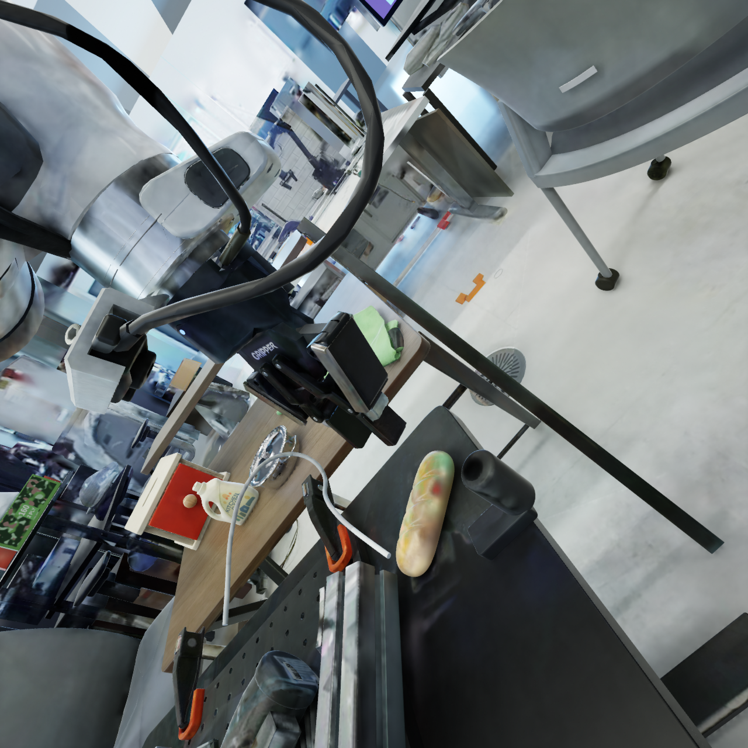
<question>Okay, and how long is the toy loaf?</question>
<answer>98 mm</answer>
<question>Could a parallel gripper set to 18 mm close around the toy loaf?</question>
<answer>No</answer>
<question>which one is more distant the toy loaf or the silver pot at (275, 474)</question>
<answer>The silver pot</answer>
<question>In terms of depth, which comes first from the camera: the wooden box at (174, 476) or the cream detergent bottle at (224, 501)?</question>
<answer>The cream detergent bottle</answer>
